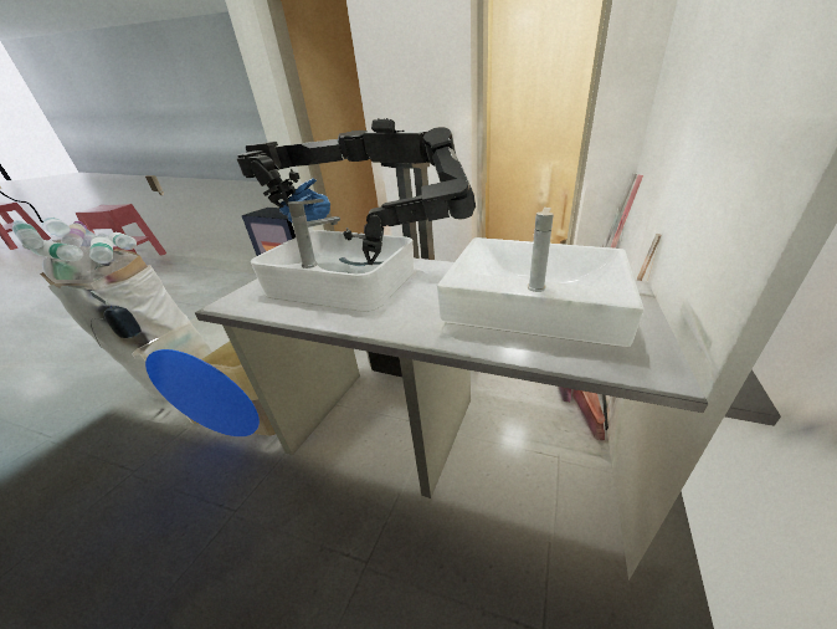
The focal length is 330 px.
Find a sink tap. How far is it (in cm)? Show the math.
Position in the image: (540, 269)
Edge pixels: (536, 292), (542, 231)
Size in the image = sqrt((542 - 536)**2 + (292 - 231)**2) = 61 px
Physical size ~ 16.1 cm
Depth = focal length * physical size / size in the image = 330 * 16.1 / 61 = 87.1 cm
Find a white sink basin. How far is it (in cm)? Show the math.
Position in the image: (483, 284)
Edge pixels: (446, 274), (640, 300)
Size in the image = sqrt((640 - 446)**2 + (300 - 274)**2) = 196 px
Physical size ~ 52.6 cm
Depth = focal length * physical size / size in the image = 330 * 52.6 / 196 = 88.6 cm
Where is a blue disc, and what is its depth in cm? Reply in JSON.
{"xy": [198, 382], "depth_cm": 140.9}
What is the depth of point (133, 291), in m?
1.474
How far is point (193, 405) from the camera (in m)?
1.537
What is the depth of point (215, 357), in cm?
176.5
